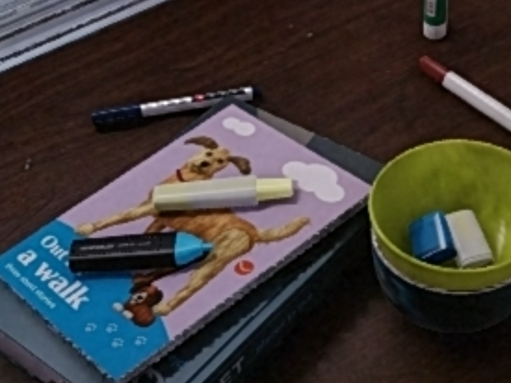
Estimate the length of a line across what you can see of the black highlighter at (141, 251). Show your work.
Physical span ≈ 9.7 cm
Opposite edges: (68, 257), (213, 246)
Span in the image = √((213 − 68)² + (257 − 246)²) = 145 px
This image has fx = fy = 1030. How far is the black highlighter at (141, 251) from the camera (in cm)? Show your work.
Depth = focal length × physical span / span in the image = 1030 × 9.7 / 145 = 68.9 cm
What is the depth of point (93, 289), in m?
0.69
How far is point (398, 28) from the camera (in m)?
0.90
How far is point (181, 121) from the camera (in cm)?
85.6
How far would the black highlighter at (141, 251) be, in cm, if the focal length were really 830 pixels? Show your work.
Depth = focal length × physical span / span in the image = 830 × 9.7 / 145 = 55.5 cm
